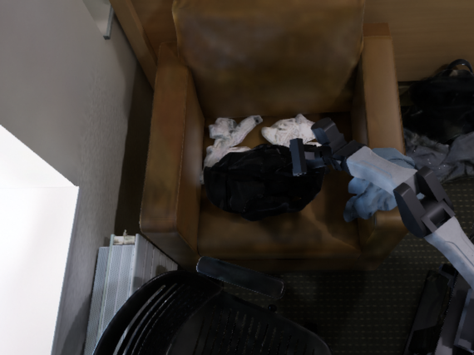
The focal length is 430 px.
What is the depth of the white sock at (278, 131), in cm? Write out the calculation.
True span: about 12.9 cm
Edges: (264, 137), (298, 125)
Apparent span = sqrt((298 - 264)^2 + (137 - 125)^2) = 36 px
Depth = focal length * true span / apparent span = 430 * 12.9 / 36 = 154.1 cm
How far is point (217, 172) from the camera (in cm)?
137.3
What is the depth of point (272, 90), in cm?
147.3
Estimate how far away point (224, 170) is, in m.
1.369
